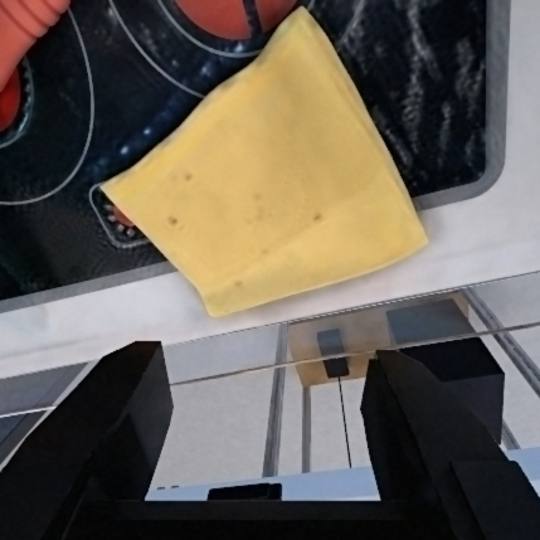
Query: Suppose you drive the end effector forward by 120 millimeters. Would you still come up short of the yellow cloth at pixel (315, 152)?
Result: nope
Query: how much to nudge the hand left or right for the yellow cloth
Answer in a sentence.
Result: The lateral move that lines the hand up with the yellow cloth is 18 millimeters to the right.
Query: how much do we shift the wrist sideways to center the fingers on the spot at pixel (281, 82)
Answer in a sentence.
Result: Relative to the jaws, the side-to-side position of the spot at pixel (281, 82) is 5 millimeters to the right.
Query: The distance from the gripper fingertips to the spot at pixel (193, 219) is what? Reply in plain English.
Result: Straight-line range from the fingertips to the spot at pixel (193, 219): 85 millimeters.
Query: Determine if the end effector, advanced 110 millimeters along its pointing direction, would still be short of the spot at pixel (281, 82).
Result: nope
